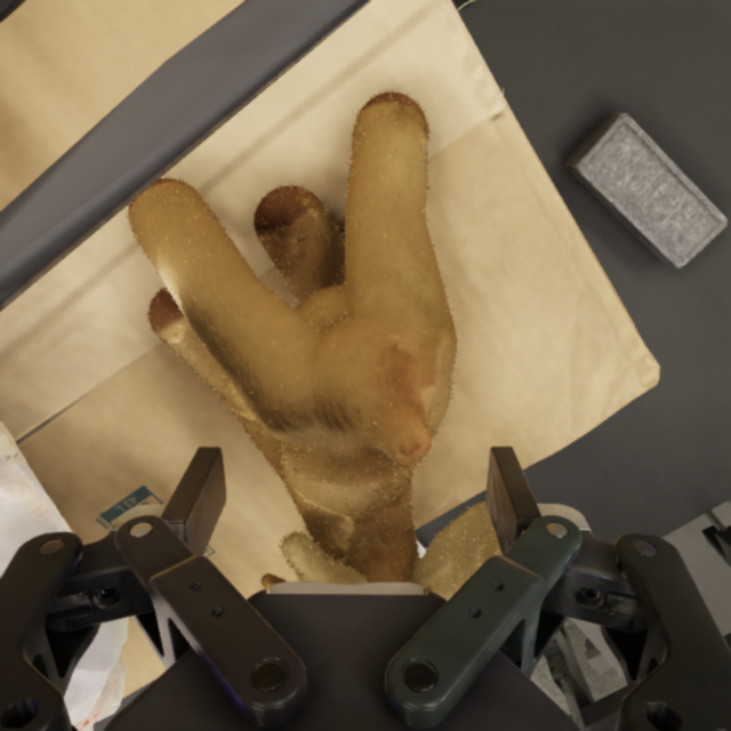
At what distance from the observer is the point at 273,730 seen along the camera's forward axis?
0.099 m

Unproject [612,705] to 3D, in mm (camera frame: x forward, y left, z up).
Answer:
(577, -242, -332)

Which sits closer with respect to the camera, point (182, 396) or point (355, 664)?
point (355, 664)

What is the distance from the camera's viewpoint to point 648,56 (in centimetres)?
43.8

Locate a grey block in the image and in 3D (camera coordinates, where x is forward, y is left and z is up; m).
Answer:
(644, 183), at (0.446, -0.211, 0.138)

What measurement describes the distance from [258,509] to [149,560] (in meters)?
0.150

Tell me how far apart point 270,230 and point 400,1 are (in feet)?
0.279

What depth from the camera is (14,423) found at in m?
0.257

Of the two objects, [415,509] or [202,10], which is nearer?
[202,10]

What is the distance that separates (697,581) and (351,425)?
143.9 centimetres

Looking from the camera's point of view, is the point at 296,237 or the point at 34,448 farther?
the point at 34,448

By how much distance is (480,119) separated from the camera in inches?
8.18

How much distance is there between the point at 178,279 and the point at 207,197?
0.178 feet

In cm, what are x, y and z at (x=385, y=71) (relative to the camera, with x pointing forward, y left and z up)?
(20.1, -0.7, 10.0)

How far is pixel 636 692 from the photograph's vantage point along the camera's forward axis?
103mm

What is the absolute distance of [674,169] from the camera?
17.36 inches

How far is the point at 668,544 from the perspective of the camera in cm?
13.8

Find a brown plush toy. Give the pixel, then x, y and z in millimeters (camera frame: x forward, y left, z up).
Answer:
(337, 366), at (156, 7, 0)

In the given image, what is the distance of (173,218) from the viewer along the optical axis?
187 millimetres
